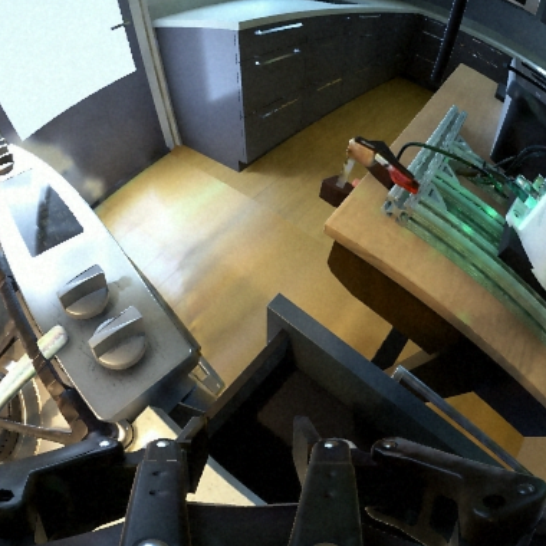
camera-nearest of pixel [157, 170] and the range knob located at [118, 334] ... The range knob located at [118, 334].
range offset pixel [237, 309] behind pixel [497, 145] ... 86.2 centimetres.
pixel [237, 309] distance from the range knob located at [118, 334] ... 103.1 centimetres.
